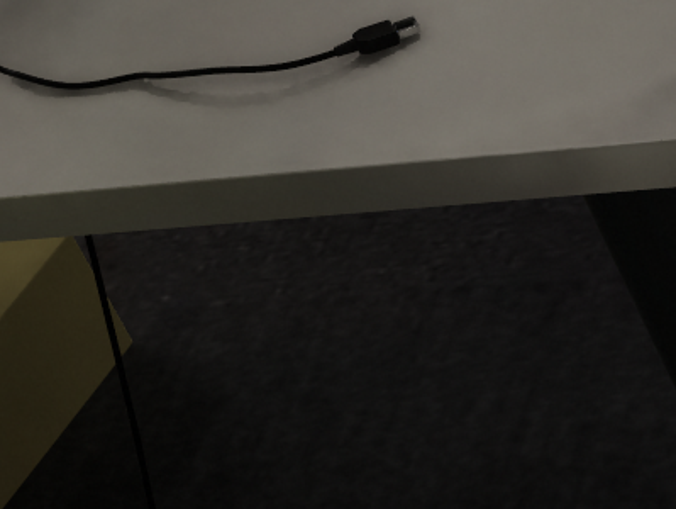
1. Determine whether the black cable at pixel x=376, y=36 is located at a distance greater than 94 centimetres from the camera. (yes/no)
yes
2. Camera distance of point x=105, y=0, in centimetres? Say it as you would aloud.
one hundred ninety-four centimetres
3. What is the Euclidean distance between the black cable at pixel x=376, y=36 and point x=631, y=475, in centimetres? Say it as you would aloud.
eighty-five centimetres
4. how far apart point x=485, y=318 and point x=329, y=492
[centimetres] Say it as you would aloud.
twenty-one centimetres
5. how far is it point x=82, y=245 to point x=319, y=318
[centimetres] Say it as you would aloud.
thirty centimetres
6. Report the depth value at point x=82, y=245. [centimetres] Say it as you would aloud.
three hundred four centimetres
